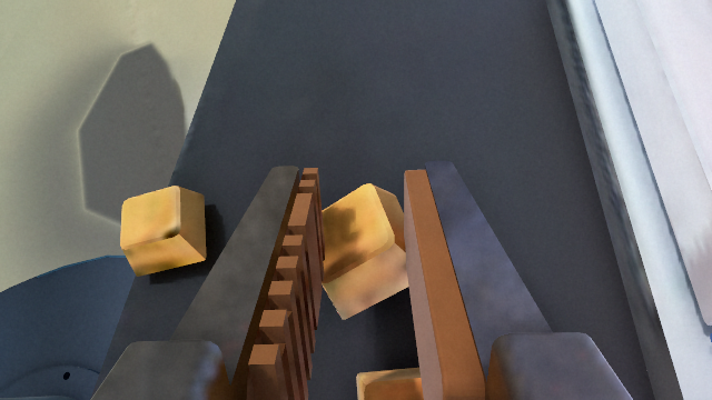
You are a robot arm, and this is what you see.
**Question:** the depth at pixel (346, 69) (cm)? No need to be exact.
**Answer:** 12cm

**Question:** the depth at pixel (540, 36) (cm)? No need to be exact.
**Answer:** 12cm

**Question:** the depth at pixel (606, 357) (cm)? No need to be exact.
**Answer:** 8cm

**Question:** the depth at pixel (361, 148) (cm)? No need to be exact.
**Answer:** 11cm

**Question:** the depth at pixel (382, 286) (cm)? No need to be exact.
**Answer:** 7cm

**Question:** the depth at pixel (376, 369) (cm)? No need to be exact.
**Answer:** 9cm

